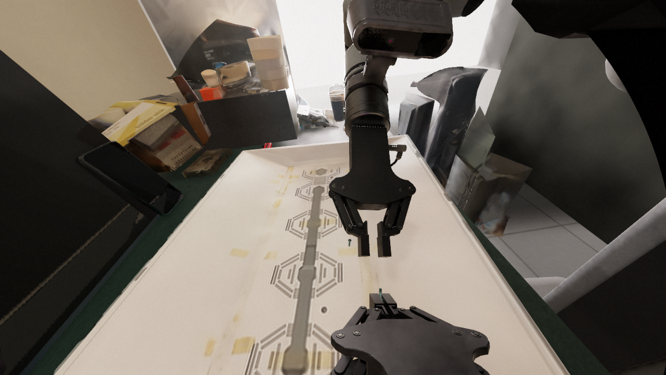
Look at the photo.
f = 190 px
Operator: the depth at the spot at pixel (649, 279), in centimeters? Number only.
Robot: 26.8
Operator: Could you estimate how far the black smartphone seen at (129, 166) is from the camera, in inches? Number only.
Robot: 15.1
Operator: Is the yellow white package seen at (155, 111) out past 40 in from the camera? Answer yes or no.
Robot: No.
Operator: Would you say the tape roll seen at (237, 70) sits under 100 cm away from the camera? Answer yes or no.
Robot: Yes.
